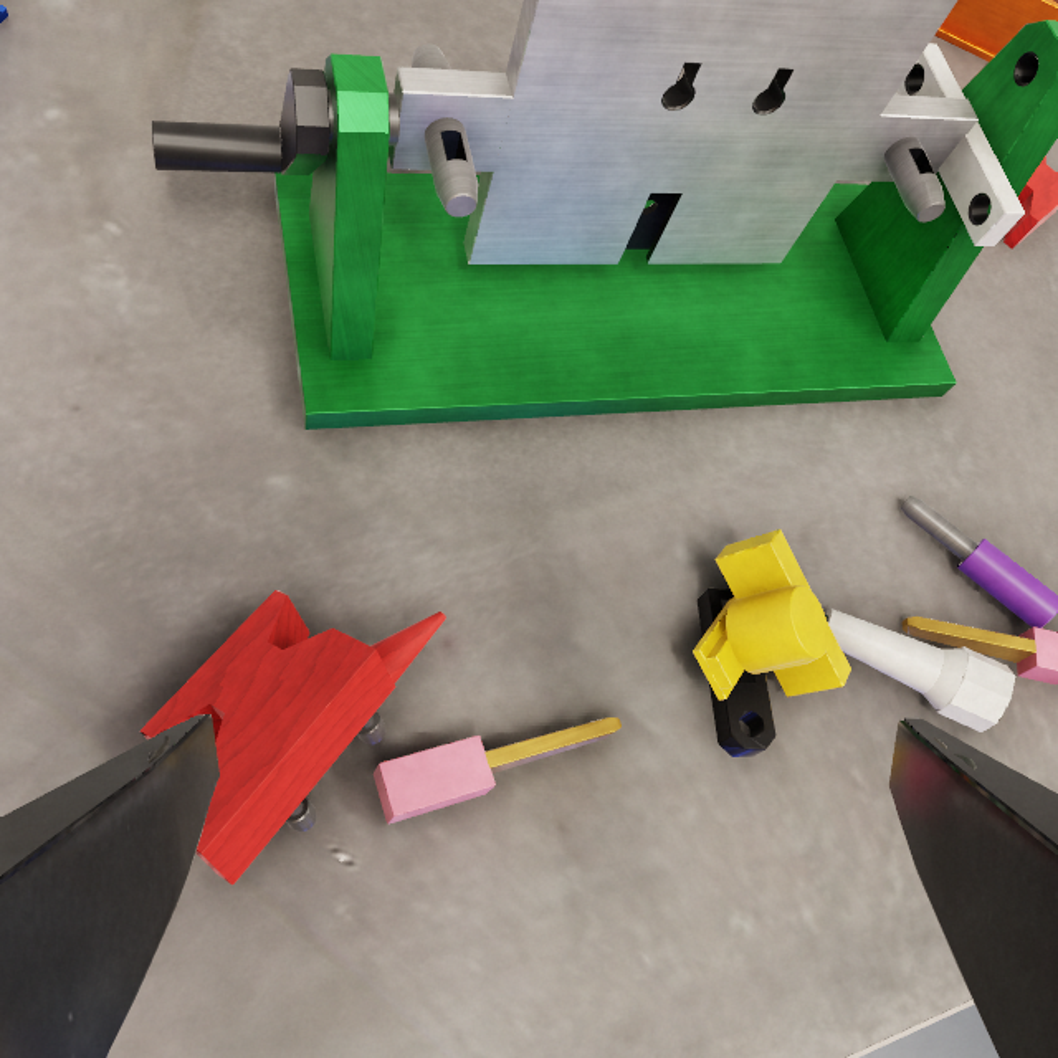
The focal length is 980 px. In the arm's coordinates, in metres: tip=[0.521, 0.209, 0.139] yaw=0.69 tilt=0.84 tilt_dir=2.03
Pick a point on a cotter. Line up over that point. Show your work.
Cotter: pixel (414, 794)
Going straight down, the gripper lands at: (407, 892)
Error right in the image ≈ -0.001 m
Error up in the image ≈ 0.024 m
Image right, in the arm's axes = (cos(yaw), sin(yaw)) = (cos(0.69), sin(0.69)) = (0.771, 0.637)
Image up, in the arm's axes = (-sin(yaw), cos(yaw)) = (-0.637, 0.771)
Move = error right * image right + error up * image up = -0.001 * (0.771, 0.637) + 0.024 * (-0.637, 0.771) = (-0.016, 0.018) m
Target = tip + move = (0.521, 0.209) + (-0.016, 0.018) = (0.505, 0.227) m
Length of the move = sqrt((-0.016)^2 + 0.018^2) = 0.024 m
Lined up already (within 0.02 m)? 0.024 >= 0.02, so no
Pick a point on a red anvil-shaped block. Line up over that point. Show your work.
Red anvil-shaped block: pixel (293, 681)
Going straight down, the gripper lands at: (407, 892)
Error right in the image ≈ -0.036 m
Error up in the image ≈ 0.047 m
Image right, in the arm's axes = (cos(yaw), sin(yaw)) = (cos(0.69), sin(0.69)) = (0.771, 0.637)
Image up, in the arm's axes = (-sin(yaw), cos(yaw)) = (-0.637, 0.771)
Move = error right * image right + error up * image up = -0.036 * (0.771, 0.637) + 0.047 * (-0.637, 0.771) = (-0.058, 0.013) m
Target = tip + move = (0.521, 0.209) + (-0.058, 0.013) = (0.463, 0.222) m
Length of the move = sqrt((-0.058)^2 + 0.013^2) = 0.059 m
Lined up already (within 0.02 m)? 0.059 >= 0.02, so no
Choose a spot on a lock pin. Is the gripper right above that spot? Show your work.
Lock pin: pixel (979, 567)
Going straight down, the gripper lands at: (407, 892)
Error right in the image ≈ 0.194 m
Error up in the image ≈ 0.114 m
Image right, in the arm's axes = (cos(yaw), sin(yaw)) = (cos(0.69), sin(0.69)) = (0.771, 0.637)
Image up, in the arm's axes = (-sin(yaw), cos(yaw)) = (-0.637, 0.771)
Move = error right * image right + error up * image up = 0.194 * (0.771, 0.637) + 0.114 * (-0.637, 0.771) = (0.077, 0.211) m
Target = tip + move = (0.521, 0.209) + (0.077, 0.211) = (0.598, 0.420) m
Length of the move = sqrt(0.077^2 + 0.211^2) = 0.225 m
Lined up (within 0.02 m)? 0.225 >= 0.02, so no
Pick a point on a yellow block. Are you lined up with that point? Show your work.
Yellow block: pixel (761, 584)
Going straight down, the gripper lands at: (407, 892)
Error right in the image ≈ 0.100 m
Error up in the image ≈ 0.090 m
Image right, in the arm's axes = (cos(yaw), sin(yaw)) = (cos(0.69), sin(0.69)) = (0.771, 0.637)
Image up, in the arm's axes = (-sin(yaw), cos(yaw)) = (-0.637, 0.771)
Move = error right * image right + error up * image up = 0.100 * (0.771, 0.637) + 0.090 * (-0.637, 0.771) = (0.020, 0.133) m
Target = tip + move = (0.521, 0.209) + (0.020, 0.133) = (0.541, 0.342) m
Length of the move = sqrt(0.020^2 + 0.133^2) = 0.134 m
Lined up (within 0.02 m)? 0.134 >= 0.02, so no
